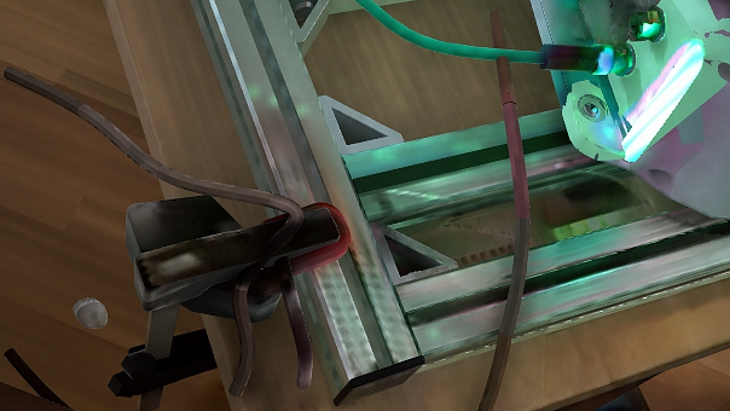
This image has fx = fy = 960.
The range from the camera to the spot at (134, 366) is 50.6 cm.
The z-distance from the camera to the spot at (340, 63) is 56.3 cm.
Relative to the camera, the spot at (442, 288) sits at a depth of 47.1 cm.
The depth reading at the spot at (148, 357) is 50.8 cm.
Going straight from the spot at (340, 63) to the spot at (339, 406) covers 20.4 cm.
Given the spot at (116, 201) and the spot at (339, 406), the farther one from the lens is the spot at (116, 201).
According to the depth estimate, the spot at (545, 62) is 48.6 cm from the camera.
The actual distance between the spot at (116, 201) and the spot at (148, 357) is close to 81.3 cm.
